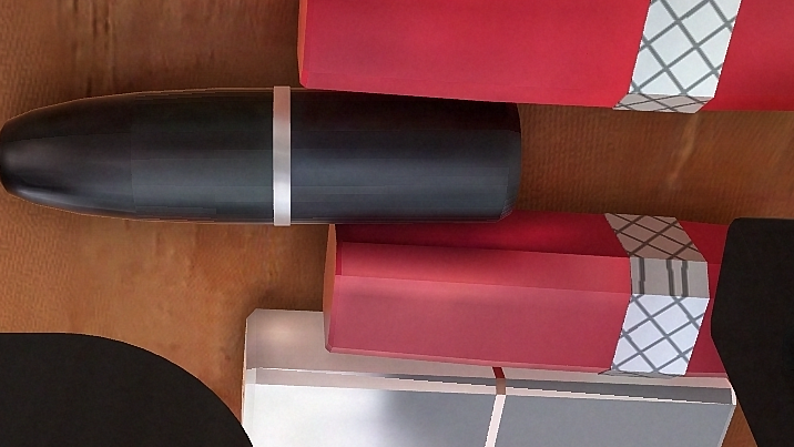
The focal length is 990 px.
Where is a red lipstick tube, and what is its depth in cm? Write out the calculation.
Position in the image: (425, 26)
Endpoints: (299, 0), (595, 16)
Size in pixels = √((595 − 299)² + (16 − 0)²) = 296 px
Actual size ≈ 3.8 cm
Depth = focal length × actual size ÷ size in pixels = 990 × 3.8 ÷ 296 = 12.7 cm
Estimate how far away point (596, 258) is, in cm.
14.6
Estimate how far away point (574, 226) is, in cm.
15.4
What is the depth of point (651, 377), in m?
0.16
